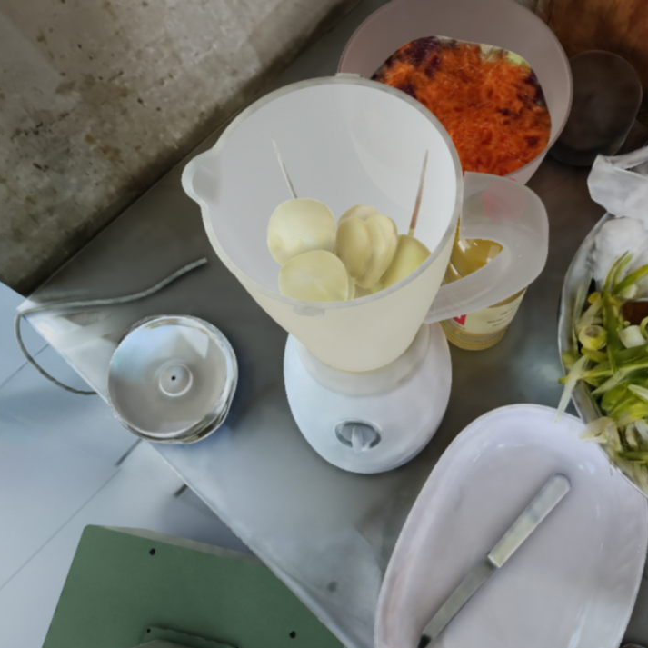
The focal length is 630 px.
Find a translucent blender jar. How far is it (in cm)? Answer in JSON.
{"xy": [338, 136], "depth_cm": 41.9}
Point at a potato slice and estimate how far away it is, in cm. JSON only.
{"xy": [378, 230], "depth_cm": 44.5}
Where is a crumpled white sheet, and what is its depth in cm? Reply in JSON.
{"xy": [641, 227], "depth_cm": 64.7}
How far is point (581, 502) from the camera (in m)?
0.677
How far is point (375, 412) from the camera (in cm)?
57.7
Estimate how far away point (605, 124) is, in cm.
73.1
